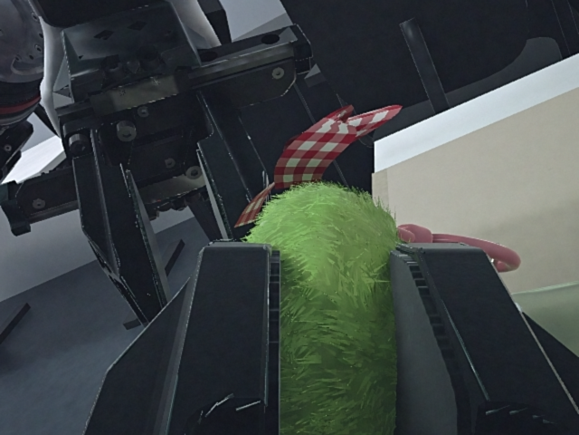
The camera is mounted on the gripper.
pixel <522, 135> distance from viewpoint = 60.7 cm
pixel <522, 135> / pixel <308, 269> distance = 57.7 cm
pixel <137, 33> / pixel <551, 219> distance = 36.7 cm
